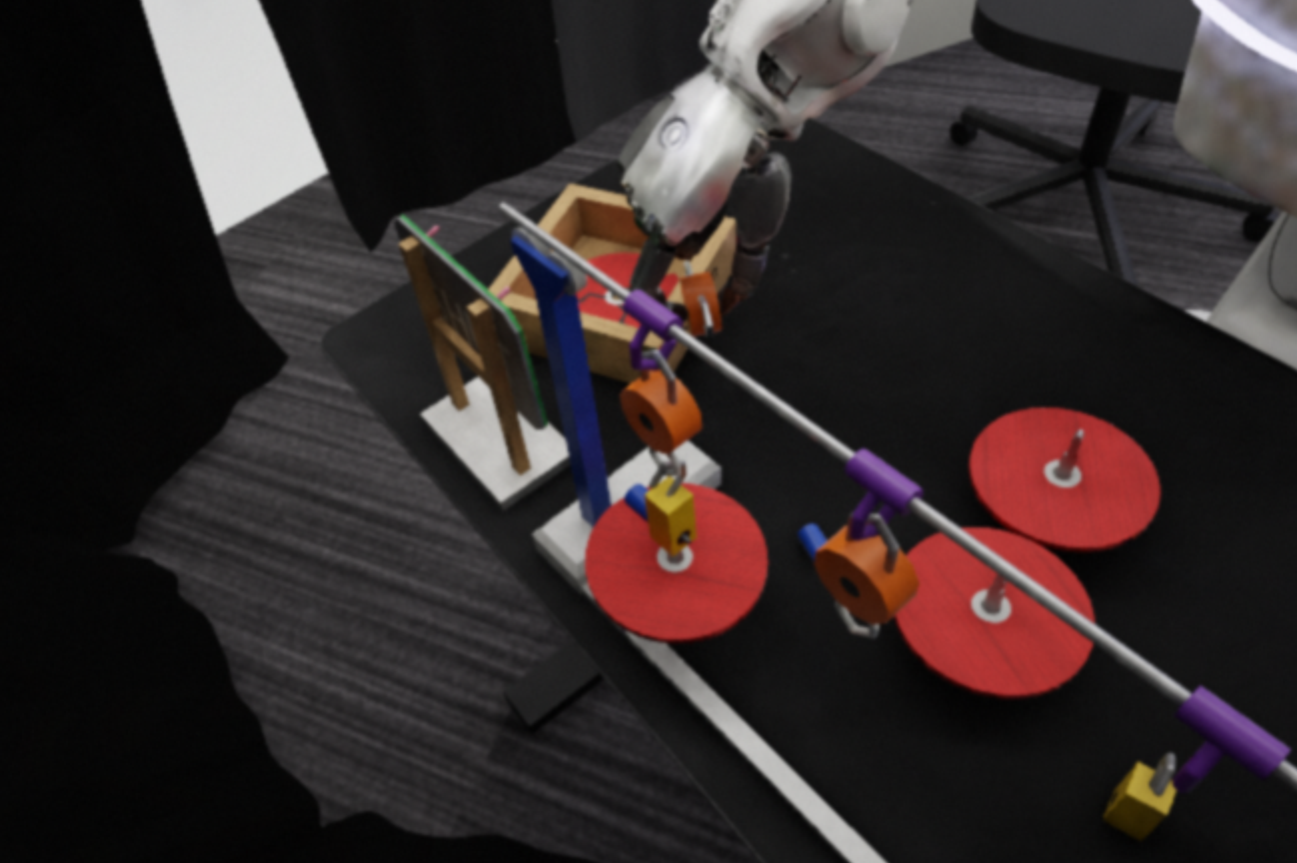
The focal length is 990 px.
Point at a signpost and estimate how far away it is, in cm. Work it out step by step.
Location: (490, 406)
Opposite edges: (413, 290), (529, 491)
Apparent size = √((529 - 413)² + (491 - 290)²) = 232 px
Real size ≈ 19.1 cm
Distance = focal length · real size / apparent size = 990 · 19.1 / 232 = 81.5 cm
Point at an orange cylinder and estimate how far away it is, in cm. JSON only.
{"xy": [698, 304], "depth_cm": 71.3}
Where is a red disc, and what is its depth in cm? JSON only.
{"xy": [1104, 498], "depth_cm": 69.4}
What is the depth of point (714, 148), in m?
0.641
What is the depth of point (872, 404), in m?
0.838
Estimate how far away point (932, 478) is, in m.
0.782
